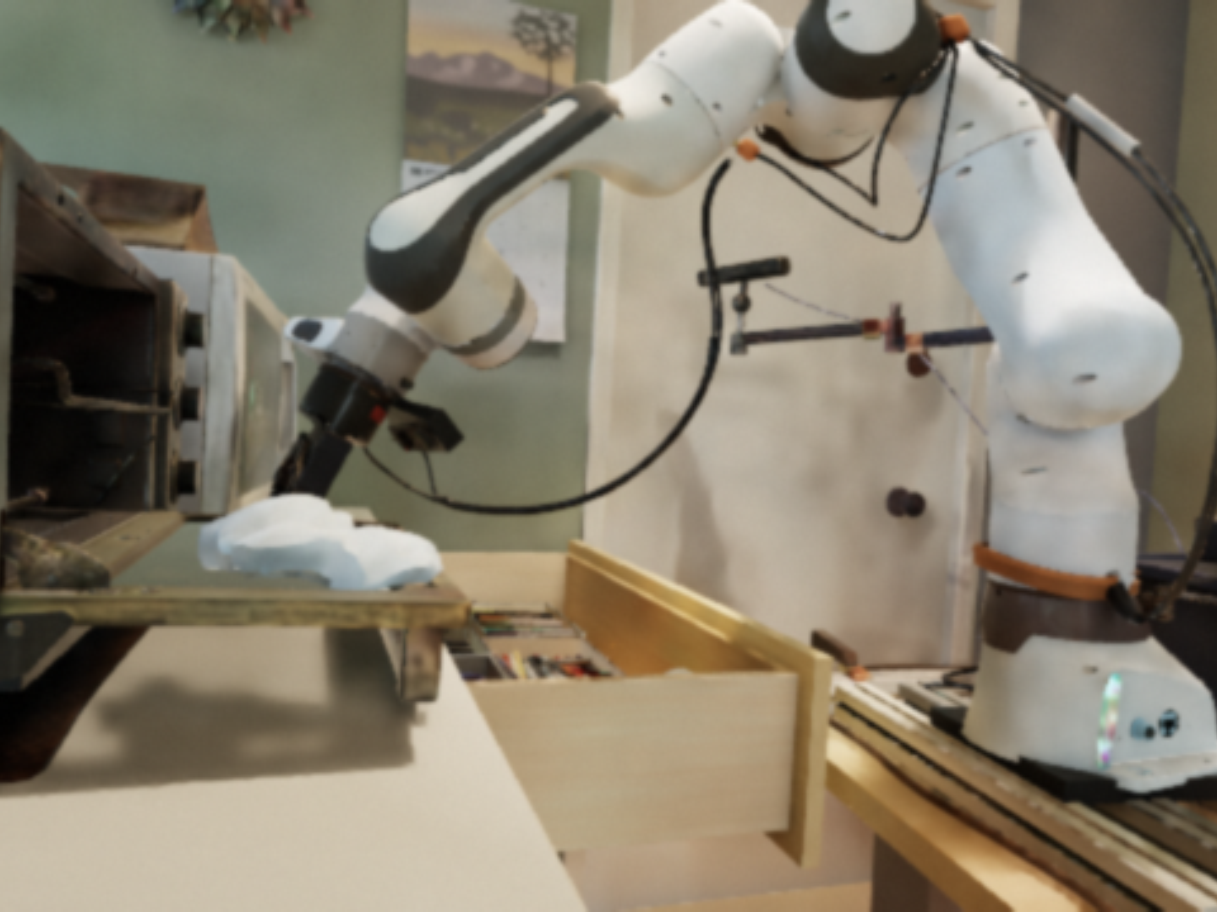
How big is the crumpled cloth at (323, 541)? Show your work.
True size ≈ 12.5 cm
Edge pixels: (200, 528), (437, 554)
Size in the image = √((437 - 200)² + (554 - 528)²) = 238 px
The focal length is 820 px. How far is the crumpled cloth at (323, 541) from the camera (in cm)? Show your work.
Depth = focal length · true size / size in the image = 820 · 12.5 / 238 = 43.1 cm
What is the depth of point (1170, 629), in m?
0.793
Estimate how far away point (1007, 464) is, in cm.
73.4
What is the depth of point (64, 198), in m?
0.394
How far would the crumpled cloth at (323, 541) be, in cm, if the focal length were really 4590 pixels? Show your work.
Depth = focal length · true size / size in the image = 4590 · 12.5 / 238 = 241.1 cm
